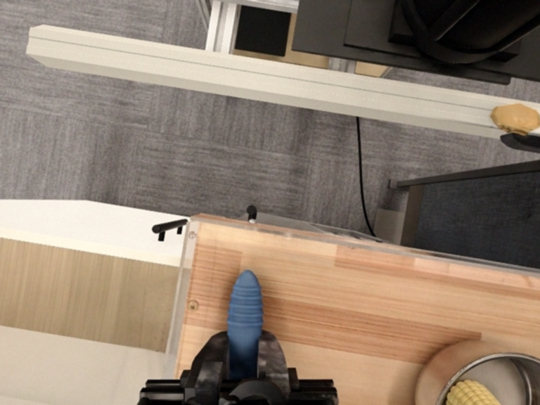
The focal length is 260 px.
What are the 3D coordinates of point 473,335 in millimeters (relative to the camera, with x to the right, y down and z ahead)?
(148, 97, 194)

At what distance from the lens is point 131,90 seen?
780 millimetres

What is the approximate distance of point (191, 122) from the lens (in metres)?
0.784

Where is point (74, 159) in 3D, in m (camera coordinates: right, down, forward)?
(-0.597, -0.131, 0.776)

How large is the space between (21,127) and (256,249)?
98.3 centimetres

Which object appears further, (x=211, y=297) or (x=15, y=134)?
(x=15, y=134)

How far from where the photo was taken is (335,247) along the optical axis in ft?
0.629

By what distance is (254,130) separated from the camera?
2.588 feet

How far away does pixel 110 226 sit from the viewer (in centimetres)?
41.9

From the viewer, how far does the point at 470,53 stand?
17.4 centimetres

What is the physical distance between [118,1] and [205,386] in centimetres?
105.0

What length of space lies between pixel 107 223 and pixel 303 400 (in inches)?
16.76

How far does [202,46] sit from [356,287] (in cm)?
84.2

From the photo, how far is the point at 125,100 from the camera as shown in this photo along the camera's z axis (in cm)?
77.9

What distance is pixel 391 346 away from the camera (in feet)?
0.633

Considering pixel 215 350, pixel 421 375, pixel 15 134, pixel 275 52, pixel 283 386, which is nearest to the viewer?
pixel 283 386

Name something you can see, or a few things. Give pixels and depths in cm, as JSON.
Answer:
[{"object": "white cupboard door", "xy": [100, 233], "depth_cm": 35.7}]

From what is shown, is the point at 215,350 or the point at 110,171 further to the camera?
the point at 110,171
